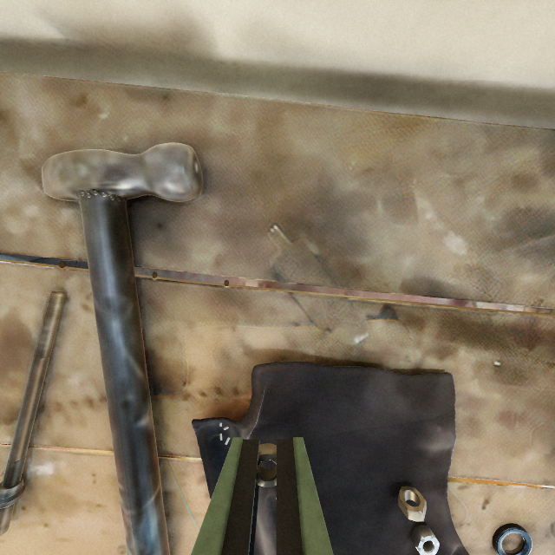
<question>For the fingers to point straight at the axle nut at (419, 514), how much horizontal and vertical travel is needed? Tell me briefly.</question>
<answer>103 millimeters right and 85 millimeters down should do it.</answer>
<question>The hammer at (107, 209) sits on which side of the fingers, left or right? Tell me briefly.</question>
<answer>Left, as far as I can tell.</answer>
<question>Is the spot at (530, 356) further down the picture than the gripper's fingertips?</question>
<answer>No.</answer>
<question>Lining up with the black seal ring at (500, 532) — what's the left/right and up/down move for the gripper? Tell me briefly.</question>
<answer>186 millimeters right and 128 millimeters down.</answer>
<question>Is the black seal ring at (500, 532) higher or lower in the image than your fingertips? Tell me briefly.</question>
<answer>In the image, the black seal ring at (500, 532) appears lower than the fingertips.</answer>
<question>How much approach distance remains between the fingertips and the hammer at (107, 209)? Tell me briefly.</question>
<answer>The hammer at (107, 209) is 55 millimeters ahead.</answer>
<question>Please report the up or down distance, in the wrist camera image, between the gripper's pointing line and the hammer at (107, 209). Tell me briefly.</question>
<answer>About 125 millimeters up.</answer>
